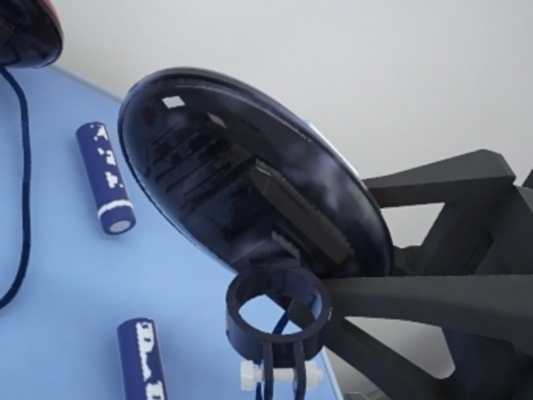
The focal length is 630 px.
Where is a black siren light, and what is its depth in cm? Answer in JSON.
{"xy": [174, 147], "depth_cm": 16.8}
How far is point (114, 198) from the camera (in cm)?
25.2
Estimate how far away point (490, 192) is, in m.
0.225
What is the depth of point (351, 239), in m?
0.188
